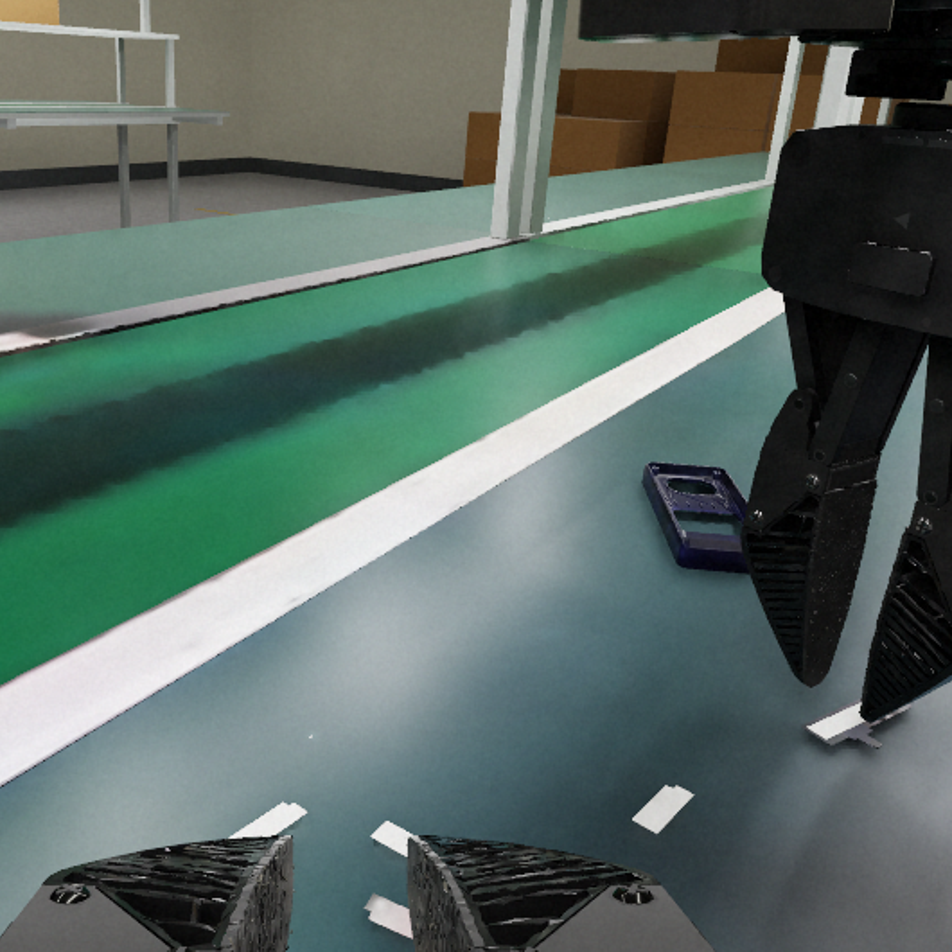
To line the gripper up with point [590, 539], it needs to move 11cm to the right.
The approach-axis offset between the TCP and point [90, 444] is 37cm.
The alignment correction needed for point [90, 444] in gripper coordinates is 14cm to the left and 11cm up.
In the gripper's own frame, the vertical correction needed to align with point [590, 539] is 6cm up.
